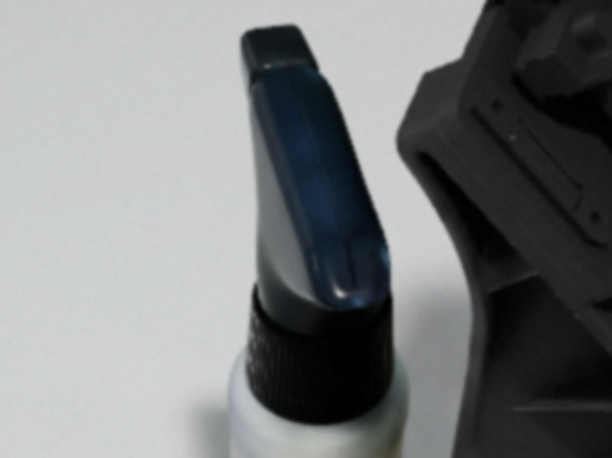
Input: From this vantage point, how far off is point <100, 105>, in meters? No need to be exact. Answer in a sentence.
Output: It's roughly 1.3m from the lens.
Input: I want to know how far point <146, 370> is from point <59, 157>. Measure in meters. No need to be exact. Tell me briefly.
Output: About 0.1m.
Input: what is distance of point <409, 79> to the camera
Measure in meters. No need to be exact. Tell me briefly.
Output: Roughly 1.3m from the viewpoint.
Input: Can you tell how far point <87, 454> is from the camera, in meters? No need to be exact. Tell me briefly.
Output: 1.2m.
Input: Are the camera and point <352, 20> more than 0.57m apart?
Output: Yes.
